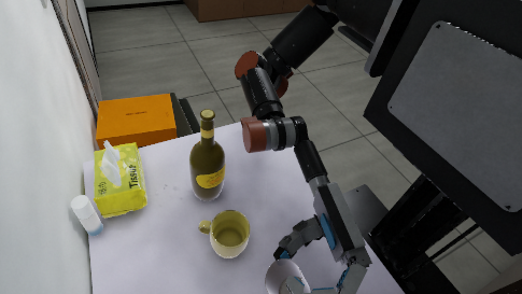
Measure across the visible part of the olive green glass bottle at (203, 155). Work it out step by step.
Physical span ≈ 7.8 cm
Endpoints: (189, 155), (224, 155)
Span in pixels = 224 − 189 = 35 px
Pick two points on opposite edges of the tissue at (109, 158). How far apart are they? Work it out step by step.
Physical span ≈ 8.9 cm
Endpoints: (108, 142), (111, 181)
Span in pixels = √((111 − 108)² + (181 − 142)²) = 39 px
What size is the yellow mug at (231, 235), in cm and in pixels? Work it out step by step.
Physical span ≈ 9.1 cm
Endpoints: (215, 215), (243, 250)
Span in pixels = √((243 − 215)² + (250 − 215)²) = 45 px
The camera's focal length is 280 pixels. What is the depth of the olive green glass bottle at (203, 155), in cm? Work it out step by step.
Distance from the camera = focal length × physical span / span in pixels = 280 × 7.8 / 35 = 62.4 cm
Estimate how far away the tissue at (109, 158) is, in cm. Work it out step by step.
Distance from the camera = focal length × physical span / span in pixels = 280 × 8.9 / 39 = 63.9 cm
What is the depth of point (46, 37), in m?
0.762
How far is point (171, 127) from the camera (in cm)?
114.2
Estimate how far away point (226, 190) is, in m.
0.753
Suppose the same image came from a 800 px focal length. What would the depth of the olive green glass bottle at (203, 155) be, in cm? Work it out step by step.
Distance from the camera = focal length × physical span / span in pixels = 800 × 7.8 / 35 = 178.3 cm
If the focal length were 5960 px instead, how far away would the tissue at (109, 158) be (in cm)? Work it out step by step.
Distance from the camera = focal length × physical span / span in pixels = 5960 × 8.9 / 39 = 1360.1 cm
